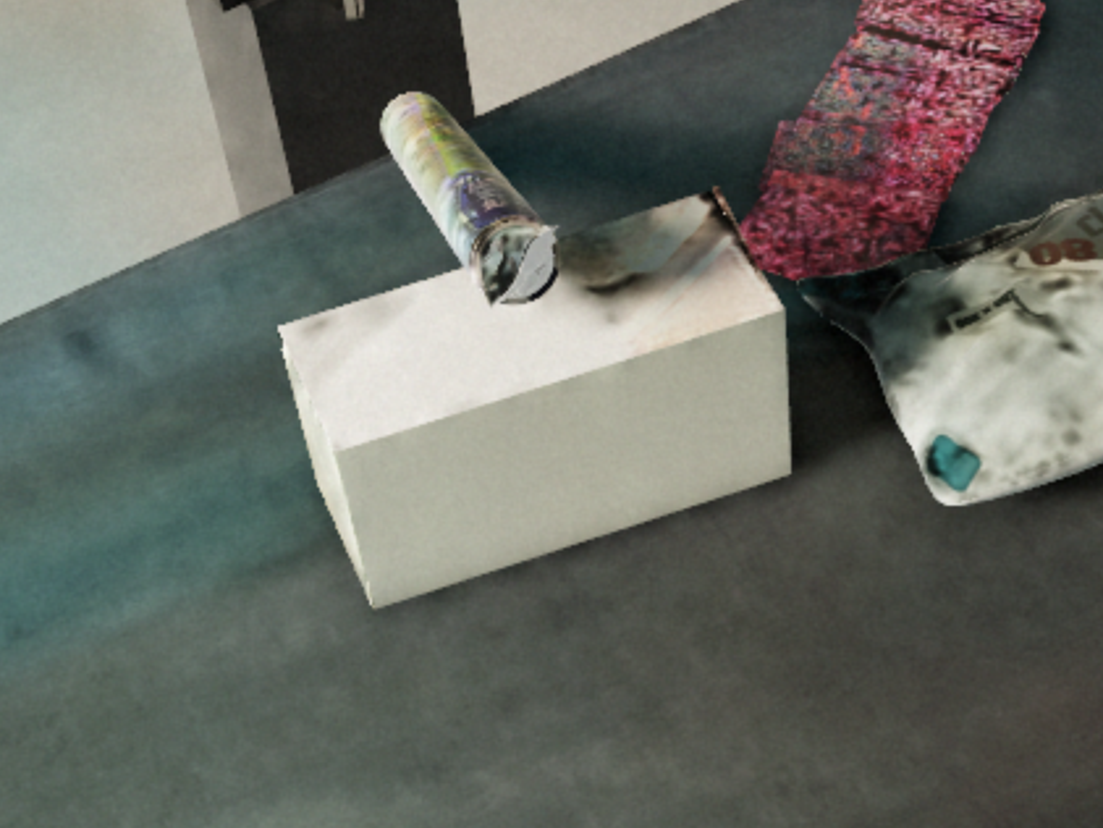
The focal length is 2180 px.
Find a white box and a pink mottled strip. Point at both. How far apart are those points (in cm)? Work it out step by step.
White box: at (423, 368), depth ~ 95.1 cm
Pink mottled strip: at (889, 148), depth ~ 114.5 cm
Difference in the image plane ~ 28.2 cm
Depth difference = 114.5 - 95.1 = 19.4 cm
Total distance = sqrt(difference in the image plane**2 + depth difference**2) = sqrt(28.2**2 + 19.4**2) = 34.2 cm
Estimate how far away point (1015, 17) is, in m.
1.207
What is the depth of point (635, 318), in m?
0.948
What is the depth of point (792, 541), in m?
0.974
